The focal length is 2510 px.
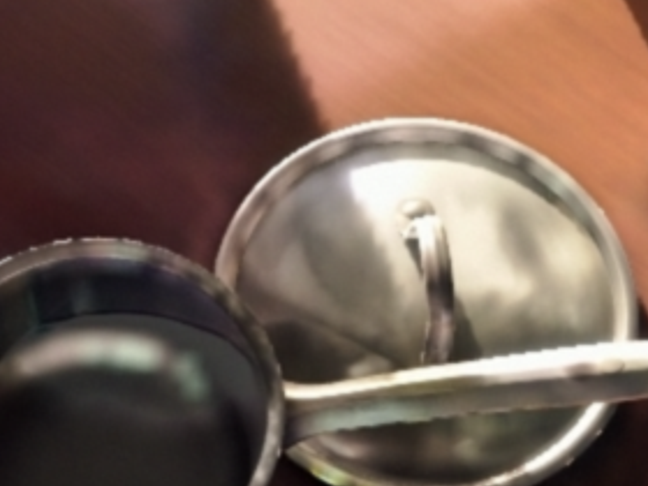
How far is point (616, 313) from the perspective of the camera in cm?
114.1

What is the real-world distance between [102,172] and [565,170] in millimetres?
217

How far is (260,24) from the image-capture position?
1204 mm

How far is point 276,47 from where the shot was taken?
119.8 centimetres

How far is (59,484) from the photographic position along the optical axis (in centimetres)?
108.6

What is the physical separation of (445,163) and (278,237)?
0.088 metres

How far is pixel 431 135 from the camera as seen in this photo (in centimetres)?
117.5

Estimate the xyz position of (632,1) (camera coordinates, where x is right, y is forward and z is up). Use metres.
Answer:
(0.152, 1.224, 0.119)

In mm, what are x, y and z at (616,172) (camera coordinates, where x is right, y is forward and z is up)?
(138, 1179, 33)

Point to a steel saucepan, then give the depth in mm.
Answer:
[35,380], 1107 mm

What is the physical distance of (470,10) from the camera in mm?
1215

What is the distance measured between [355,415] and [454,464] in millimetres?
89

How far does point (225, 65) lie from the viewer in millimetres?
1192

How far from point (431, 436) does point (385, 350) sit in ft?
0.145

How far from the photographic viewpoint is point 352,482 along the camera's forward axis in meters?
1.091
